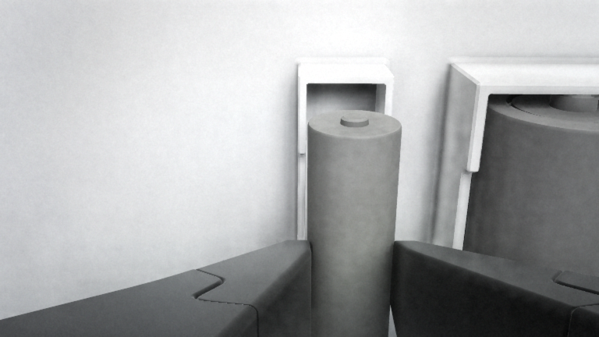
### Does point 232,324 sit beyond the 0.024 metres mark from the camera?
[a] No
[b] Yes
[b]

